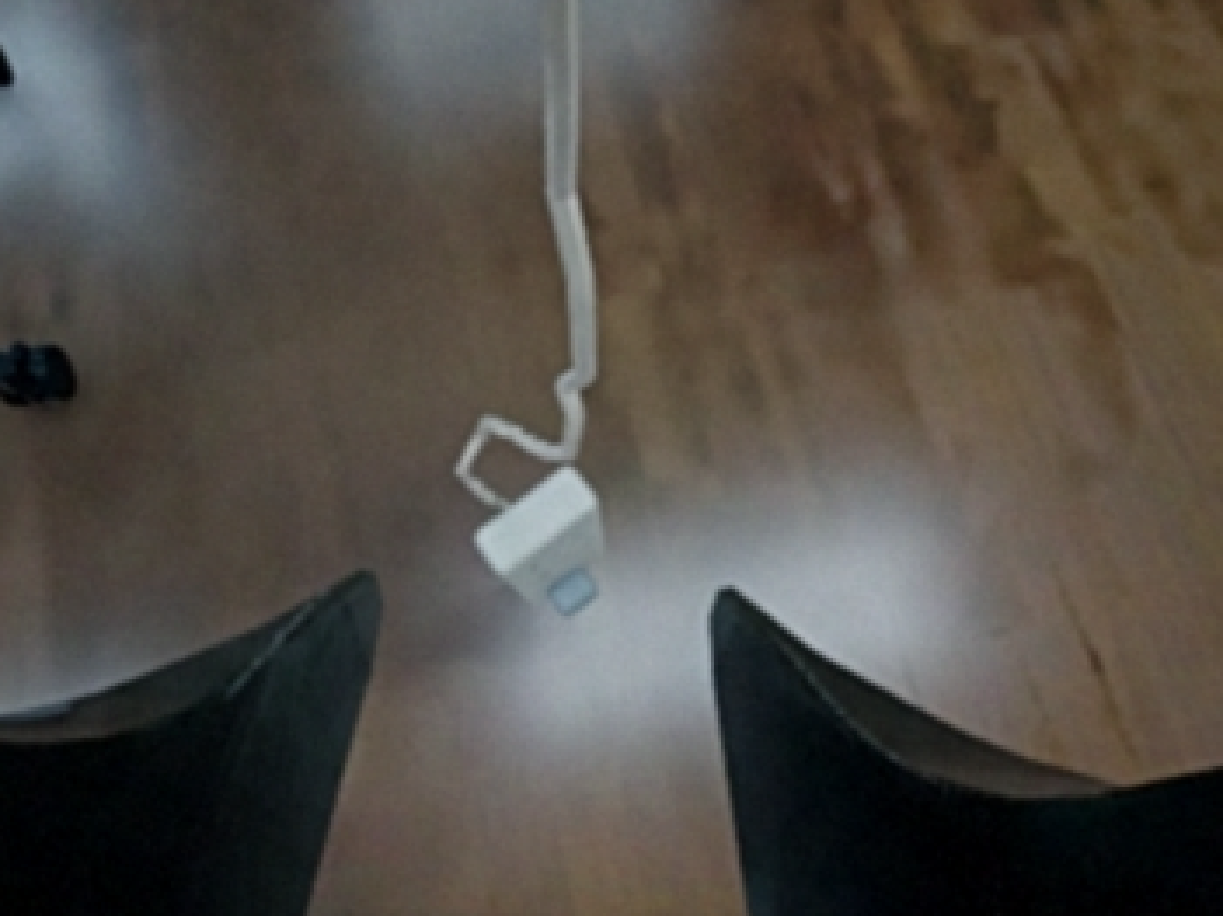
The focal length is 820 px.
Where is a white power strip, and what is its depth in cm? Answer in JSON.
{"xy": [517, 548], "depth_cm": 46.0}
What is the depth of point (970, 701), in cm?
72.7
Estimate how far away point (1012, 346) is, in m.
0.826
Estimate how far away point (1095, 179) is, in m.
0.881
